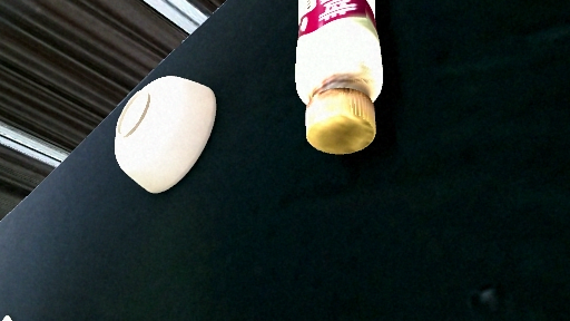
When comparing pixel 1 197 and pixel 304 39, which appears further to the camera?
pixel 1 197

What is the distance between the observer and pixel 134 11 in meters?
1.055

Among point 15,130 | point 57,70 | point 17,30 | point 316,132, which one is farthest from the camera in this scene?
point 15,130

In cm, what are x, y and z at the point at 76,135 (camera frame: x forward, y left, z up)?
(124.8, 53.5, 6.4)

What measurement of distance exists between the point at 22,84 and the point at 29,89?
1.9 centimetres

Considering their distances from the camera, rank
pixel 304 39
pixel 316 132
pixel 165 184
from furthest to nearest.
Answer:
pixel 165 184 → pixel 304 39 → pixel 316 132

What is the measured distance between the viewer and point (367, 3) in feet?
1.029

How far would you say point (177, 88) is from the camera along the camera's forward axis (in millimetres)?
442

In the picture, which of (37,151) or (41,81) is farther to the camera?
(37,151)

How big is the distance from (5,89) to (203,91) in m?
0.878

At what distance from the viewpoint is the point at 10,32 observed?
1033mm

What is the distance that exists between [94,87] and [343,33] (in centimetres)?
101.1

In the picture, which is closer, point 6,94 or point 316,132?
point 316,132

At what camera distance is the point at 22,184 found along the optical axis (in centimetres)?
123.0

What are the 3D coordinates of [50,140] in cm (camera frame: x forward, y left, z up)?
(124.3, 59.9, 5.0)

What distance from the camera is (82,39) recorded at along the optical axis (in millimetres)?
1076

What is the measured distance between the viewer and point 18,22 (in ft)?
3.352

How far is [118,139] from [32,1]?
719 mm

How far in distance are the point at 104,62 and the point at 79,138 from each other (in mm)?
243

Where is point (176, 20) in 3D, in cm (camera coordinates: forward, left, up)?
(107.9, 24.1, 31.0)

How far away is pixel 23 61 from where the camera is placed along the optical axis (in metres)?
1.084

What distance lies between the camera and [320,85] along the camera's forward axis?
0.928 ft

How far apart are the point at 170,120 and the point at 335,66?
196 mm
